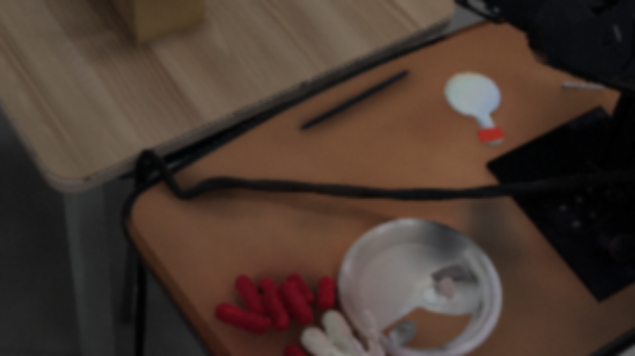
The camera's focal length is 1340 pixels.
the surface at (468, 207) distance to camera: 5.2ft
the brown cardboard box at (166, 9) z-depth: 5.5ft
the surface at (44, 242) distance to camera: 7.8ft
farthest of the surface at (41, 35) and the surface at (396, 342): The surface at (41, 35)
